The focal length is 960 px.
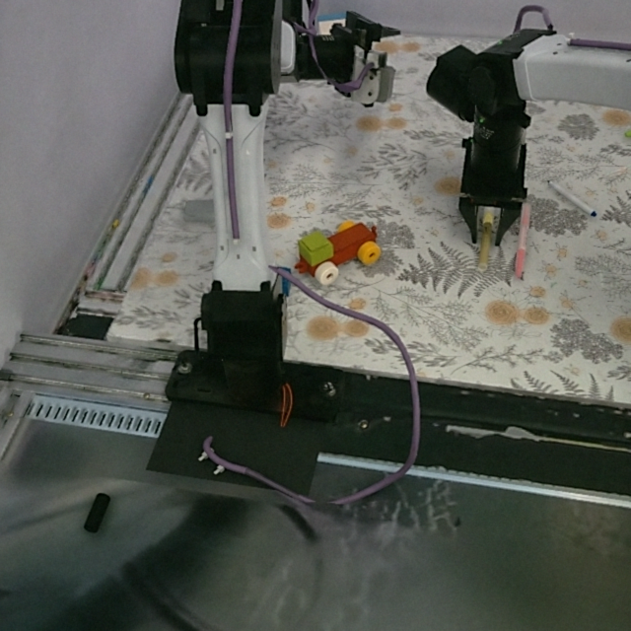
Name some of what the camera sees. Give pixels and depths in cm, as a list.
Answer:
- black cylinder [100,512]: 98.5 cm
- yellow pen [487,229]: 124.0 cm
- red toy car [344,241]: 120.9 cm

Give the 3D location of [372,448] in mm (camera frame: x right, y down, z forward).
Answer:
(61, 143, 1035)

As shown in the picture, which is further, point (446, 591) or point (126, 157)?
point (126, 157)

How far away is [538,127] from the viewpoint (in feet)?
4.573

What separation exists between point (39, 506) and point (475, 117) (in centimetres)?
64.5

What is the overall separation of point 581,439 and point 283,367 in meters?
0.339

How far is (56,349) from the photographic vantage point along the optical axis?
1.163 m

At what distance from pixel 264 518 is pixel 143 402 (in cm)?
21.5

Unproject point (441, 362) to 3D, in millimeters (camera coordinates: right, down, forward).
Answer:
(146, 54, 1112)

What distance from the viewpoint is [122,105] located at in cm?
140.3

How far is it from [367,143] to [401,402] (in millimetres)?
469

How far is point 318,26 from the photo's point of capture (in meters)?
1.563

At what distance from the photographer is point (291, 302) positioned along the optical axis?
1.190 m

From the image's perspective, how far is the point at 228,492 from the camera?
1.008 m

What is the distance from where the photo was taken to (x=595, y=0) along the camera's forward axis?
59.23 inches

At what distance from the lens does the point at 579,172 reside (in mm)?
1323

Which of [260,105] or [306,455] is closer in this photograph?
[260,105]

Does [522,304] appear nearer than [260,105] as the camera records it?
No
